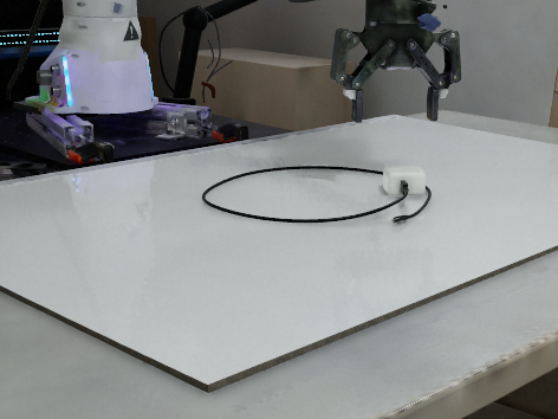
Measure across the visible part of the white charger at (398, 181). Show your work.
Actual size ≈ 5.1 cm
Edges: (383, 181), (425, 181)
Size in pixels = 425 - 383 = 42 px
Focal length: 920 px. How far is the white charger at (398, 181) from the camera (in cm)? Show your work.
Depth = focal length · actual size / size in pixels = 920 · 5.1 / 42 = 111.7 cm
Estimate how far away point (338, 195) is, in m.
1.08
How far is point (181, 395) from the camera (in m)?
0.60
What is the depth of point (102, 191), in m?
1.07
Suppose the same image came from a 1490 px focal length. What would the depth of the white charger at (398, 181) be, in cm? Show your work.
Depth = focal length · actual size / size in pixels = 1490 · 5.1 / 42 = 180.9 cm
